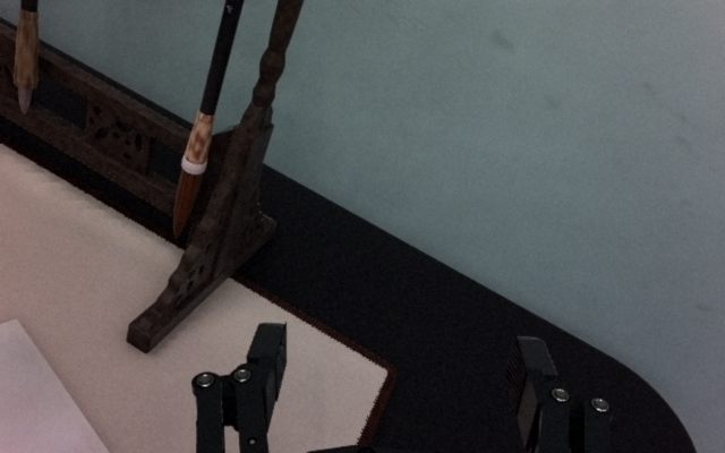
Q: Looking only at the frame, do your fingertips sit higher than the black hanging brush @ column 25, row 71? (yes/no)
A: No.
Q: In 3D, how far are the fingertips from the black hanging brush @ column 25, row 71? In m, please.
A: 0.284 meters.
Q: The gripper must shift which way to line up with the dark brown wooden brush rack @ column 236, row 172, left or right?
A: Left.
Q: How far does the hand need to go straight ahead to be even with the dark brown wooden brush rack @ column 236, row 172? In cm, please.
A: 14.2 centimeters.
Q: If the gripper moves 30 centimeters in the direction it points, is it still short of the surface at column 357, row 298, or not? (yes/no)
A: No.
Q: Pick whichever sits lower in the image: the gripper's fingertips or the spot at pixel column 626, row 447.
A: The spot at pixel column 626, row 447.
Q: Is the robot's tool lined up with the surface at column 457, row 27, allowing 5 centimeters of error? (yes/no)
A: No.
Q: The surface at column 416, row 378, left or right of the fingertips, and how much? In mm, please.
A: Right 18 millimeters.
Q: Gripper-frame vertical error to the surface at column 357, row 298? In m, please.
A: Down 0.130 meters.
